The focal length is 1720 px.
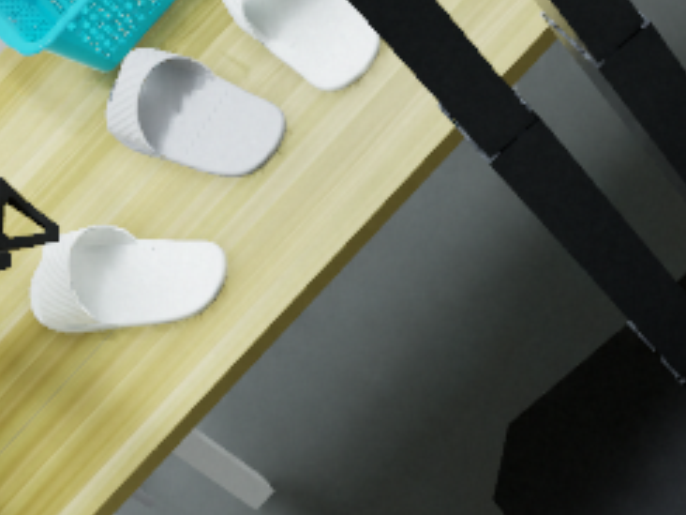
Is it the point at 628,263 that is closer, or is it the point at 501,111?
the point at 501,111

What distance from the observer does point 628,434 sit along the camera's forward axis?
1.808 metres

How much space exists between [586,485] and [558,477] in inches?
1.37

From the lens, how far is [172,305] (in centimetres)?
150.6

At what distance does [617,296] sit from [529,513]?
22.83 inches

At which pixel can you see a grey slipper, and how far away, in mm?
[147,113], 1657 mm

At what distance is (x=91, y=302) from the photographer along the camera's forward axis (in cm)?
156.6

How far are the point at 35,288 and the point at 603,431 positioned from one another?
2.029 ft

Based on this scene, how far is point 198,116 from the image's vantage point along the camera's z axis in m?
1.614

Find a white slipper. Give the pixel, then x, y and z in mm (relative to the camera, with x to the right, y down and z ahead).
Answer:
(130,277), at (-193, 18, 1554)

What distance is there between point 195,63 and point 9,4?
0.269 metres

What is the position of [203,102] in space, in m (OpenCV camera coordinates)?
(-0.131, -0.146, 1.620)

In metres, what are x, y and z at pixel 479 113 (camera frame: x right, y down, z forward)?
(0.088, -0.093, 1.127)

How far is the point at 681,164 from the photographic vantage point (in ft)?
4.060

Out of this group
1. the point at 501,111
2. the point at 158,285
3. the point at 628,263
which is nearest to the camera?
the point at 501,111

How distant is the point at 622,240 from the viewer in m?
1.259

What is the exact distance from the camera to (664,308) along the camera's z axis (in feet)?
4.352

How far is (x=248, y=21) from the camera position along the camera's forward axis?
1.643 metres
